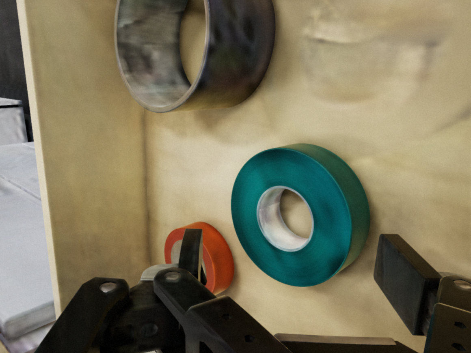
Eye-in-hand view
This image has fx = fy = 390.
In order to align with the teal tape roll at (331, 207), should the arm translate left or right? Tell me briefly. Right, judging by the image.
Is the surface at (167, 3) rightward of where the gripper currently is? Reply YES or NO. NO
Along the approach axis only, how far from the fingertips to the teal tape roll at (331, 207)? Tell me briefly. About 0.013 m.
How big is the sideways gap from the hand to the surface at (49, 302), and which way? Tell me briefly. Looks like 0.176 m to the left.
to get to the surface at (333, 13), which way does the gripper go and how far on each axis
Answer in a sentence. You'd move 0.022 m to the right, 0.097 m up and 0.042 m forward.
how far forward along the gripper's axis is the surface at (167, 3) relative to the finger tips
Tell me briefly. Around 0.102 m forward.
